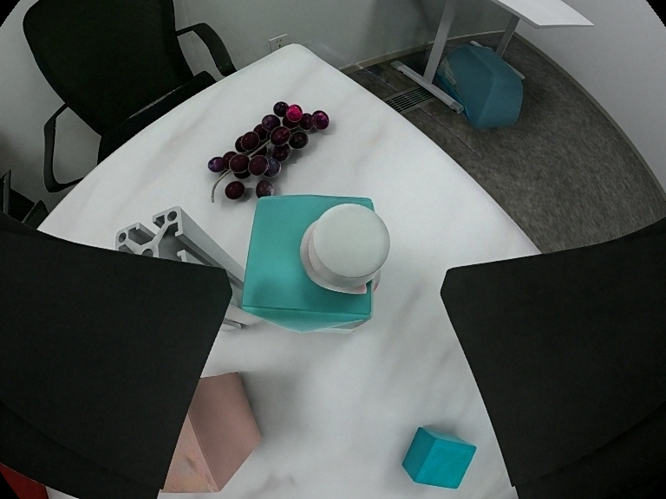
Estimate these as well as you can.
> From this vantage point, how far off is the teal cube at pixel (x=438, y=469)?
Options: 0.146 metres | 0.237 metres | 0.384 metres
0.146 metres
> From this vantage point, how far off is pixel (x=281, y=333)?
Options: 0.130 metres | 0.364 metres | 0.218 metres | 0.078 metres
0.218 metres
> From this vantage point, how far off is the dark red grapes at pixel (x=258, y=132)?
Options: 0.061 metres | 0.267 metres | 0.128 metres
0.267 metres
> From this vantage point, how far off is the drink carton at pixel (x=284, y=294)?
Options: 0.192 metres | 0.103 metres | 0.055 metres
0.103 metres
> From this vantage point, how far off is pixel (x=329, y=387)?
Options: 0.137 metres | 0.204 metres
0.204 metres
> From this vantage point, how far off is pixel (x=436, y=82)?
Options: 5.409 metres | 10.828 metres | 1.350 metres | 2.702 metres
1.350 metres
